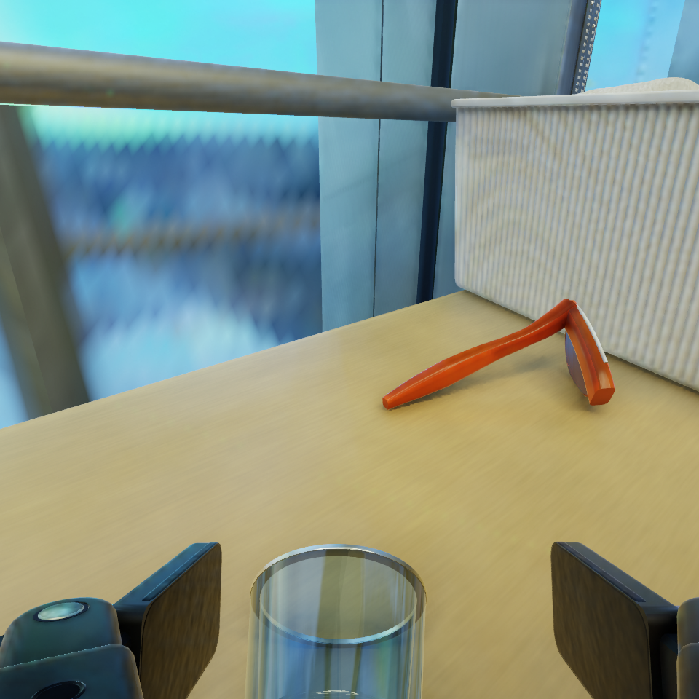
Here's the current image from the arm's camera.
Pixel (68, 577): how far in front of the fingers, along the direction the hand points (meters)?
~0.062 m
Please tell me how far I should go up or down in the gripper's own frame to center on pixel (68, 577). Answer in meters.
0.020 m down
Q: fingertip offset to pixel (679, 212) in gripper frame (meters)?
0.173 m right, 0.149 m up, 0.158 m forward
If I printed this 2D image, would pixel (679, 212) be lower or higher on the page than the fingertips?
Higher
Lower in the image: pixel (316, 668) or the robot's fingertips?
Pixel (316, 668)
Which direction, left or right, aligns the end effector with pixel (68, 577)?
Left
